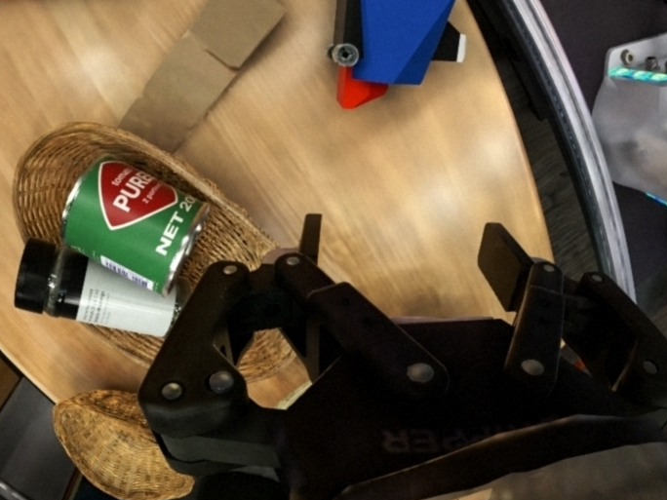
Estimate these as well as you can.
the brown basket near 125,423 camera range ... 279 mm
the brown cardboard strip near 223,16 camera range ... 190 mm
the spot at pixel 28,122 camera range ... 222 mm
